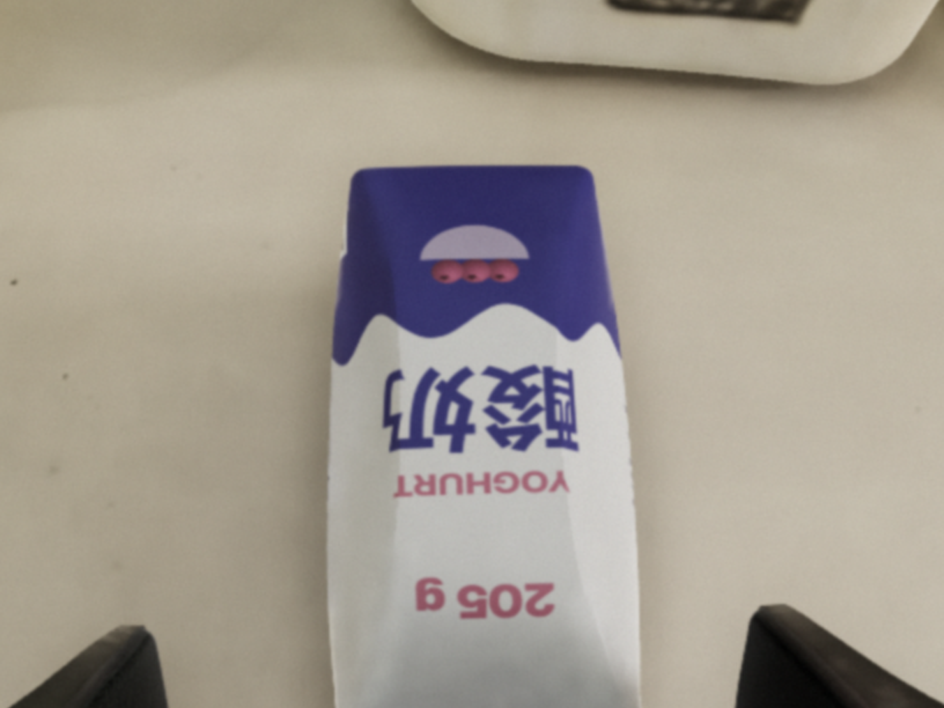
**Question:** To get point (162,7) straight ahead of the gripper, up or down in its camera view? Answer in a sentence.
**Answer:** Camera frame says up.

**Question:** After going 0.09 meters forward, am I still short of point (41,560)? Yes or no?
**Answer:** No.

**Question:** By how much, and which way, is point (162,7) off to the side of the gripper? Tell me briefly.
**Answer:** 0.082 meters left, roughly.

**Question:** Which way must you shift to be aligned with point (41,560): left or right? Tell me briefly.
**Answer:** Easy: left.

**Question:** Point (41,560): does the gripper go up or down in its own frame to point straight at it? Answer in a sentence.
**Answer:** Go down.

